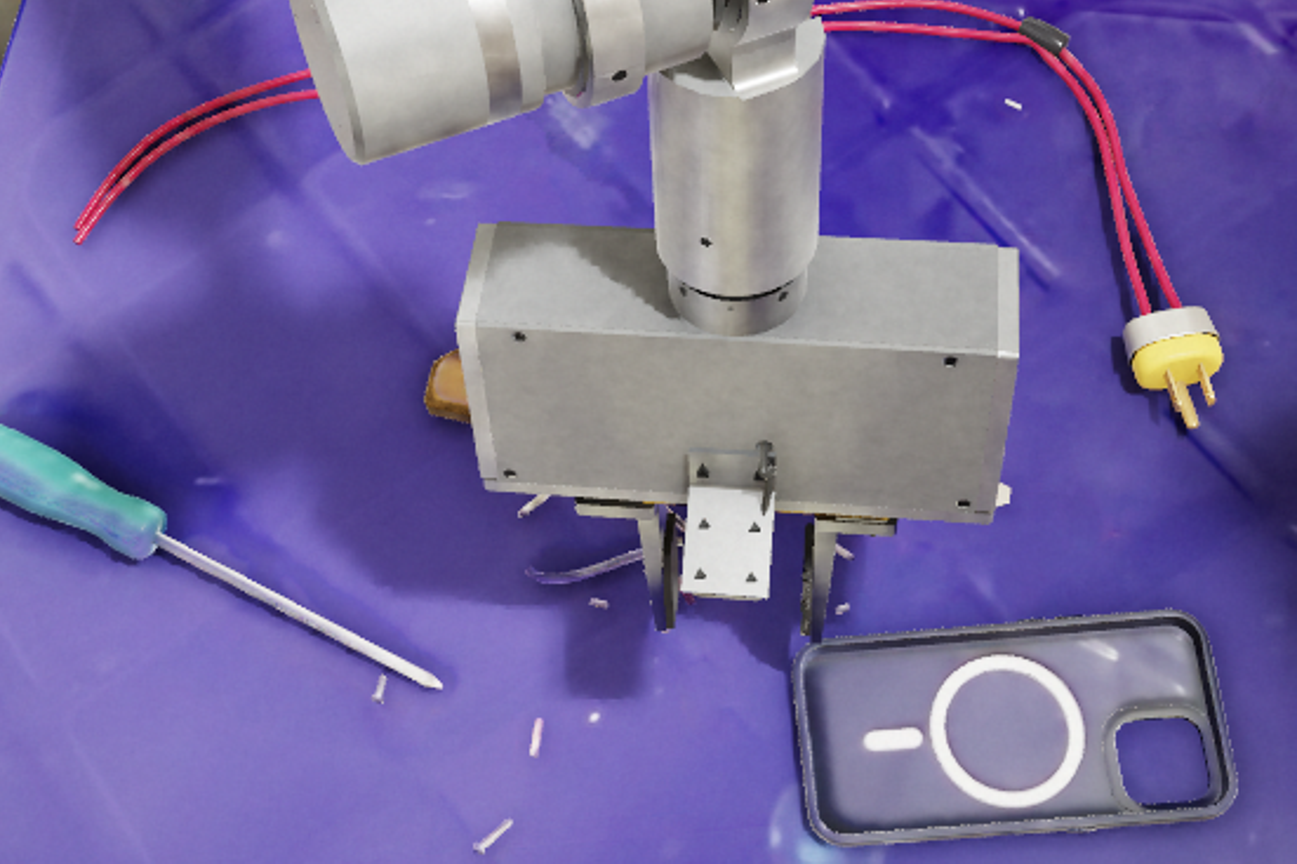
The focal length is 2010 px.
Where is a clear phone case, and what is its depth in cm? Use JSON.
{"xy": [869, 735], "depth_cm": 74.6}
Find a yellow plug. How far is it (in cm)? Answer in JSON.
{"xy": [1182, 351], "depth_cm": 76.6}
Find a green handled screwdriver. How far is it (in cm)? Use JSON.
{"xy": [130, 533], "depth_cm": 79.5}
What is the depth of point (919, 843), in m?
0.732
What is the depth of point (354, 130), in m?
0.464
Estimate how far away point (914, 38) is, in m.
0.867
